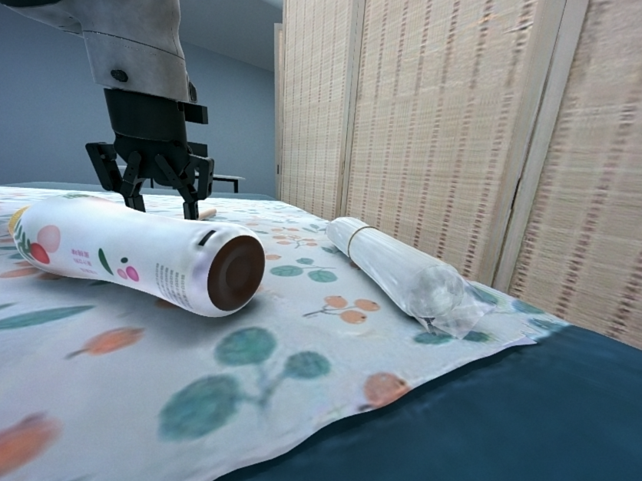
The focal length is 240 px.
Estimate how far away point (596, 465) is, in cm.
10.0
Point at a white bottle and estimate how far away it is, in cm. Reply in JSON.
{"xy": [62, 246], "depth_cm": 17.0}
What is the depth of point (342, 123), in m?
0.76
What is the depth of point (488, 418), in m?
0.12
